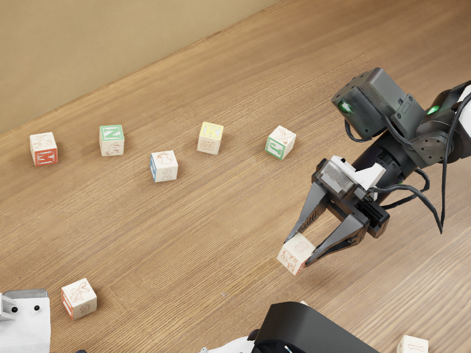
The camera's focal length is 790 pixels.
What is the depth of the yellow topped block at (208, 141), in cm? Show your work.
Actual size ≈ 4.1 cm
Edges: (206, 152), (213, 123)
Size in pixels = √((213 − 206)² + (152 − 123)²) = 30 px
Distance from the camera = focal length × actual size / size in pixels = 790 × 4.1 / 30 = 108.0 cm
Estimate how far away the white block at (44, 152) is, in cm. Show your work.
Actual size ≈ 4.2 cm
Edges: (41, 133), (46, 164)
Size in pixels = √((46 − 41)² + (164 − 133)²) = 31 px
Distance from the camera = focal length × actual size / size in pixels = 790 × 4.2 / 31 = 107.0 cm
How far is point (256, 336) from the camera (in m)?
0.429
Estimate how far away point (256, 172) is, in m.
1.103
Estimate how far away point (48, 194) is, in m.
1.023
